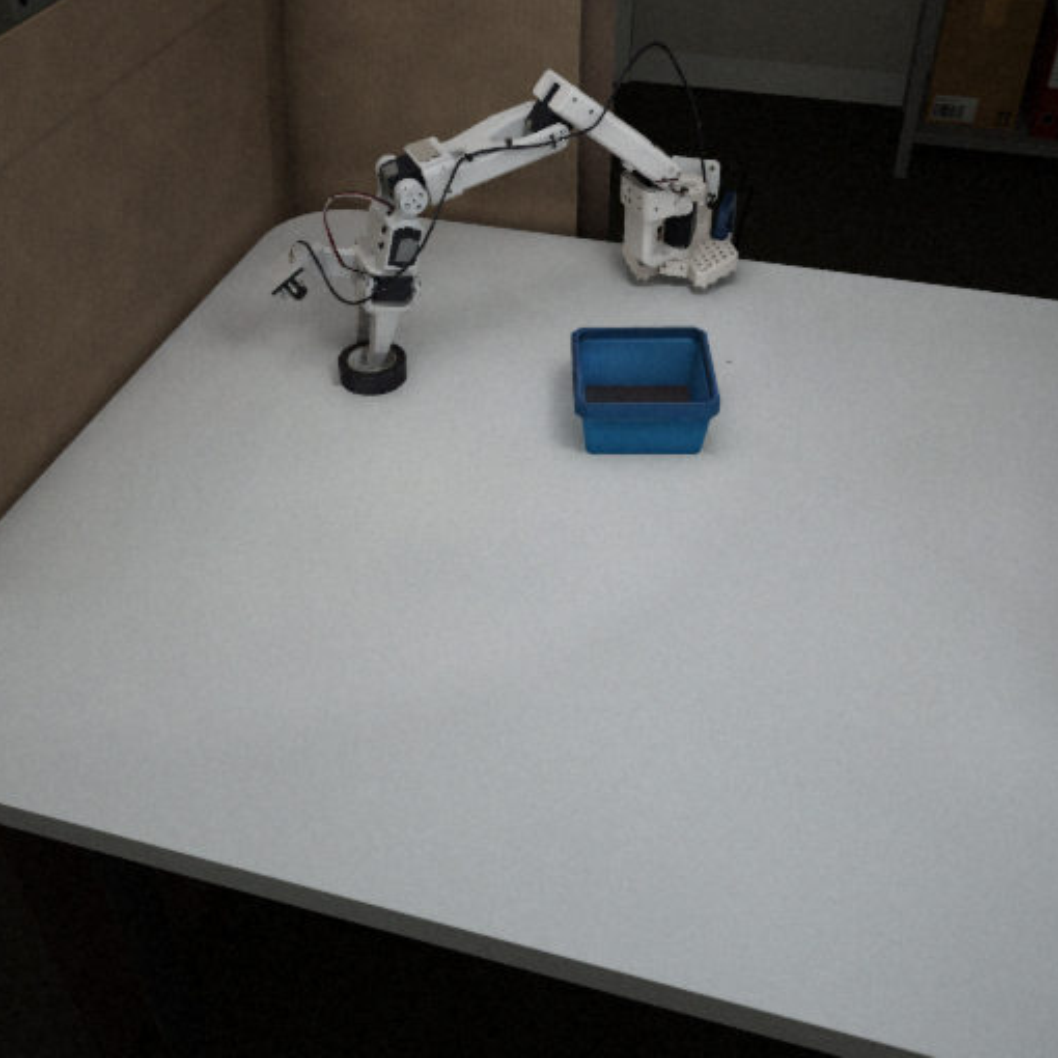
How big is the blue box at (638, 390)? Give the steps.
Real size ≈ 11.3 cm
Edges: (572, 392), (717, 389)
Size in the image = √((717 - 572)² + (392 - 389)²) = 145 px
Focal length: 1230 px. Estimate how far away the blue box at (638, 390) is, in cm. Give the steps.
Distance from the camera = focal length × real size / size in the image = 1230 × 11.3 / 145 = 95.9 cm
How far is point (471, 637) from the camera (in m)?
0.836
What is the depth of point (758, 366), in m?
1.079
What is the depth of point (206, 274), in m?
1.189
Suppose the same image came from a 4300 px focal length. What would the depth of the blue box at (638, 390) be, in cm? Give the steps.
Distance from the camera = focal length × real size / size in the image = 4300 × 11.3 / 145 = 335.1 cm
